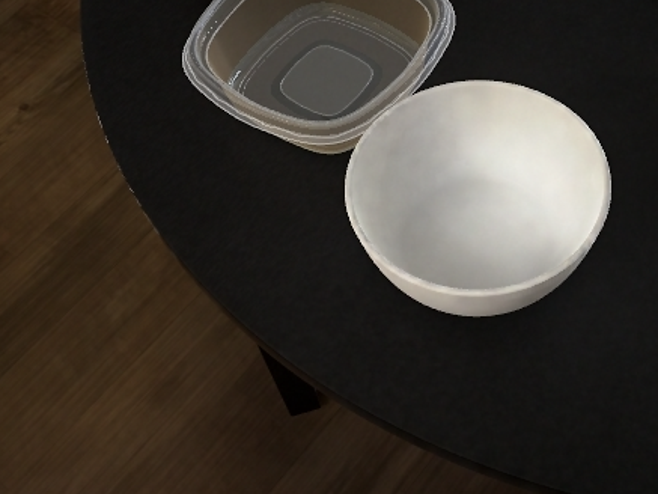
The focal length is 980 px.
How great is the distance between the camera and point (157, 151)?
0.75m

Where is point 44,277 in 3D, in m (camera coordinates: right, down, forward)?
(-0.465, 0.050, 1.611)

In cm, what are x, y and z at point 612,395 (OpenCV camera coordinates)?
(17.4, 9.1, 59.9)

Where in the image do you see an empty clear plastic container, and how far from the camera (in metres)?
(295, 8), 0.797 metres

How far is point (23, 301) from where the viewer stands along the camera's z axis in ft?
5.22

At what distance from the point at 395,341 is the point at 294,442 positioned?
79.9cm

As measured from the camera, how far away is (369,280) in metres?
0.67

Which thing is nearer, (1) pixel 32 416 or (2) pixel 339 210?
(2) pixel 339 210

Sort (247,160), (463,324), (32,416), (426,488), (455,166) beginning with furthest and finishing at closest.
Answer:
1. (32,416)
2. (426,488)
3. (247,160)
4. (455,166)
5. (463,324)

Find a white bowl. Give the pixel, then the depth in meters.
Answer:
(470, 219), 0.671 meters

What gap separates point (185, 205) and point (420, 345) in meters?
0.21

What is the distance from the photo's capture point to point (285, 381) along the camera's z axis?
1323mm

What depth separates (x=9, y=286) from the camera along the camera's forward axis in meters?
1.61

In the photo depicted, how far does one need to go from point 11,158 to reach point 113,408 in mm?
552

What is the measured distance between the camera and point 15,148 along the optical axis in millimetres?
1772

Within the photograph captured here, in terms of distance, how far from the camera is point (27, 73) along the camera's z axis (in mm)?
1871

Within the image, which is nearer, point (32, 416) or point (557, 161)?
point (557, 161)

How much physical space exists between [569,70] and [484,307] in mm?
253

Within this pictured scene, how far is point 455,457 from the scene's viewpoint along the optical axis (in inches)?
23.50
